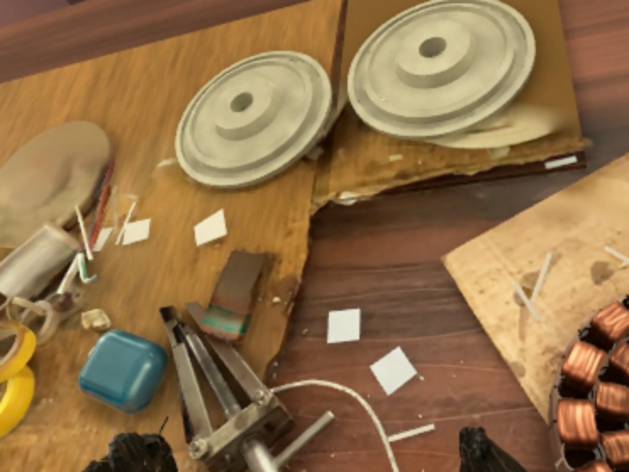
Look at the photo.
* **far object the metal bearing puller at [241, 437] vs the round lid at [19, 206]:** the round lid
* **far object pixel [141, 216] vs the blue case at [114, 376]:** pixel [141, 216]
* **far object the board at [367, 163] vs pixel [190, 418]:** the board at [367, 163]
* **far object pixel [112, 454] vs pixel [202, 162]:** pixel [202, 162]
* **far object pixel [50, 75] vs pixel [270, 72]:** pixel [50, 75]
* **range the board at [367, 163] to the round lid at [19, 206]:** 12.3 inches
